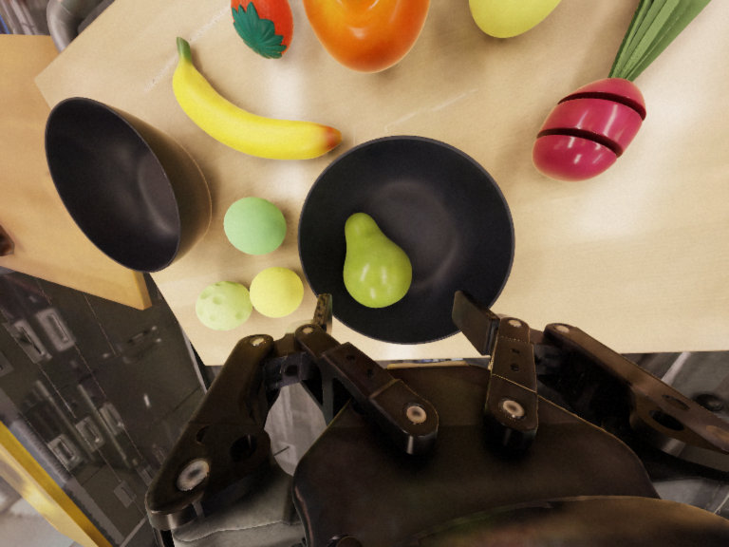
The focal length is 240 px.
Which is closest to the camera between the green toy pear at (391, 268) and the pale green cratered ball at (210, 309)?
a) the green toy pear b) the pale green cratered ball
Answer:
a)
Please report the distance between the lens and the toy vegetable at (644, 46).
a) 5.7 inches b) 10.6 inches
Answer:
a)
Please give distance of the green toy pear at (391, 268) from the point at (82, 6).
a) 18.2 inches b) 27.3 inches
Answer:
a)
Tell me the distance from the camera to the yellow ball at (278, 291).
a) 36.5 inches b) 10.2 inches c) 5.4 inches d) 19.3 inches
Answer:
b)
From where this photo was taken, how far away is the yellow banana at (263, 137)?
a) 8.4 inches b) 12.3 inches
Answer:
a)
